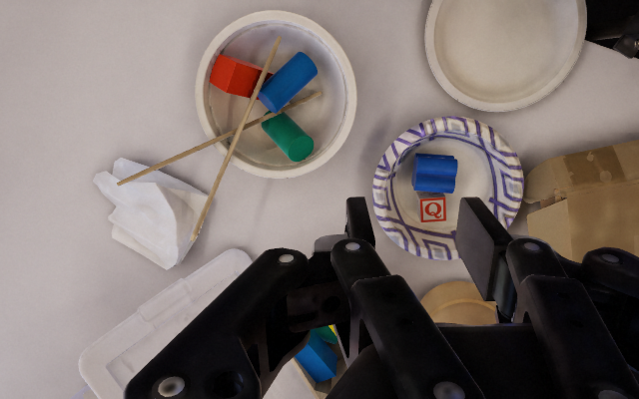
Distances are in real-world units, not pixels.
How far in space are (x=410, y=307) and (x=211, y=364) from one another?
40 mm

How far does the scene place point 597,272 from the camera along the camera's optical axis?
0.115 meters

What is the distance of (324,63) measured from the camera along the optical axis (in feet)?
1.476

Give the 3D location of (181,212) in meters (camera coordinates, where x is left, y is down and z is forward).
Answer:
(0.154, 0.015, 0.494)

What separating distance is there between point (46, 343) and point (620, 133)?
29.09 inches

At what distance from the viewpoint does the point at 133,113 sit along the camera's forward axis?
1.629 ft

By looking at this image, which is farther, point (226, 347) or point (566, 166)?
point (566, 166)

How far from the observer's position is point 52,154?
51.9 cm

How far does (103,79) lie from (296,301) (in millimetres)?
467

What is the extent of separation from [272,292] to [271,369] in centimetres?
2.2

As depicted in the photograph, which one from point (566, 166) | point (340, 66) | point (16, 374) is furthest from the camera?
point (16, 374)

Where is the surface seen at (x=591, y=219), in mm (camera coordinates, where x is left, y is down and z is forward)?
(-267, 20, 435)

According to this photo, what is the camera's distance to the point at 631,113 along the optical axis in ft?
1.479

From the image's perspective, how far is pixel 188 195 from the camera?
504 millimetres

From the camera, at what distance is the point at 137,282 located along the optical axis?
557 mm

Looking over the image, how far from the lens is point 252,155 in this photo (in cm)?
45.3

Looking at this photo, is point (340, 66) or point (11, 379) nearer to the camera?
point (340, 66)
